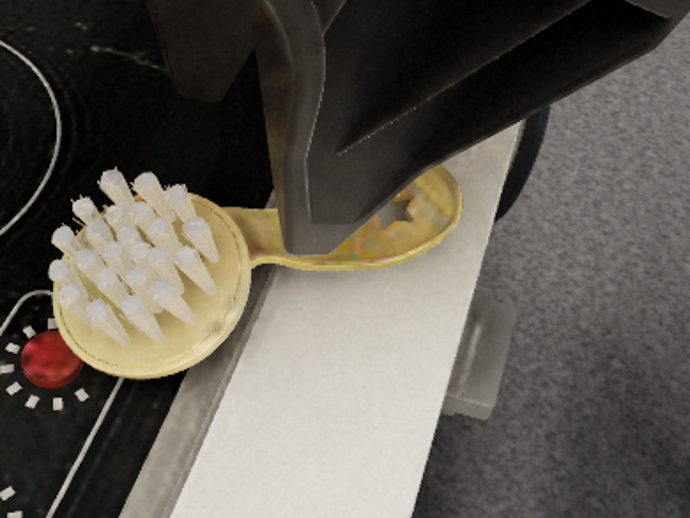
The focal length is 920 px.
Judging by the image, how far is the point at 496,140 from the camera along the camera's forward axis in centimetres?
23.6

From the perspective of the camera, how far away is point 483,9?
0.437ft

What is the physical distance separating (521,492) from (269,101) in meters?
0.796

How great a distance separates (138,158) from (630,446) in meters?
0.798

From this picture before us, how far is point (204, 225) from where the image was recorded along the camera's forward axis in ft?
0.541

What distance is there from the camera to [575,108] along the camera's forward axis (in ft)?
3.931

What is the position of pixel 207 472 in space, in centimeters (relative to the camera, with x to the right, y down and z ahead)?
(-2.6, 4.1, 17.4)

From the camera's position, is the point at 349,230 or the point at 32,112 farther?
the point at 32,112

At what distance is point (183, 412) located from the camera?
176mm

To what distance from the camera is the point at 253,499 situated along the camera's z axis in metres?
0.172

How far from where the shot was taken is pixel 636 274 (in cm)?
104.4

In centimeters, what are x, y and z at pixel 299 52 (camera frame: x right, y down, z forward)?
(-0.5, -2.4, 10.8)

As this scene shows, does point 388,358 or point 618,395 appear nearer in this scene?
point 388,358

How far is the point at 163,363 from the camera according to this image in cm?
17.0

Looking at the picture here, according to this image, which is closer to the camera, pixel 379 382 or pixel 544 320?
pixel 379 382

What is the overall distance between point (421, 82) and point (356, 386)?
0.073 meters

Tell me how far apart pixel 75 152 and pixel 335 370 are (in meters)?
0.082
